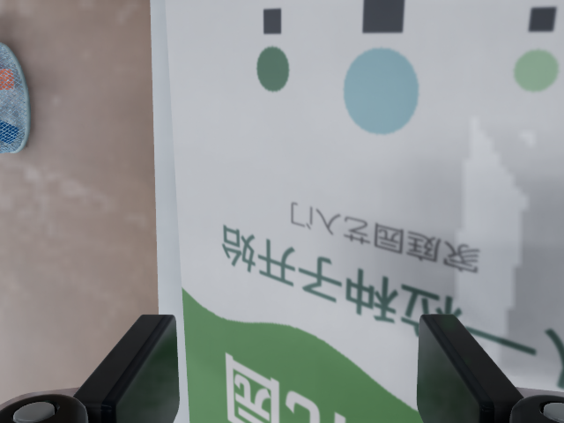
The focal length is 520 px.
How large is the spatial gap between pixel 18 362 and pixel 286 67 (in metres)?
0.469

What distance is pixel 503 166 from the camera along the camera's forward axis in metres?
0.112

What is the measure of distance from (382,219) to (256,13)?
0.069m

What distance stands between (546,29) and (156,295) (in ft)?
0.860

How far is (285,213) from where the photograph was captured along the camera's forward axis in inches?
6.21

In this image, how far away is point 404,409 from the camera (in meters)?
0.142

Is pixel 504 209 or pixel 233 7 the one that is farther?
pixel 233 7

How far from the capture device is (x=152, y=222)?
11.86 inches

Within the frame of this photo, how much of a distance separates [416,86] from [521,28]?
2.5 centimetres

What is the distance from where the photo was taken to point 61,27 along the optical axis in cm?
32.7

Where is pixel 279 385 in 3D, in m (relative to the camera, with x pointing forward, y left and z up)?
(0.175, 0.001, -0.058)

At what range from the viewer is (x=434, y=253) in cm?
12.6

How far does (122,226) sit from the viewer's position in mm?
325

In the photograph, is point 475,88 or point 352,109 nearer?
point 475,88

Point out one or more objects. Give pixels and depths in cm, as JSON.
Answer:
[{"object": "mesh pen cup", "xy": [19, 118], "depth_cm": 39.0}]

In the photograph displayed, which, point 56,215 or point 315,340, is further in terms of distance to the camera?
point 56,215

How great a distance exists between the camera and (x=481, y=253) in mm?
119

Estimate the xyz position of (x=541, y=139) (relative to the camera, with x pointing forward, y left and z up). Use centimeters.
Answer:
(10.5, -5.3, 1.5)
